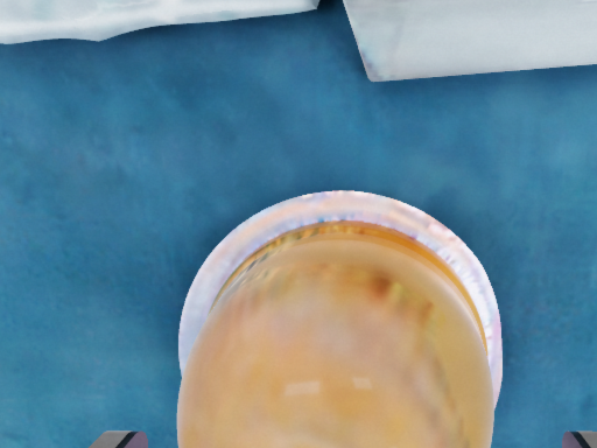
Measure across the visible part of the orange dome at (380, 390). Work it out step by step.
True size ≈ 6.3 cm
Edges: (179, 387), (498, 392)
Apparent size = √((498 - 179)² + (392 - 387)²) = 319 px
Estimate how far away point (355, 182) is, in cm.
12.8
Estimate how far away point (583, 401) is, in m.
0.139
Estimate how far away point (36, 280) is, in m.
0.134
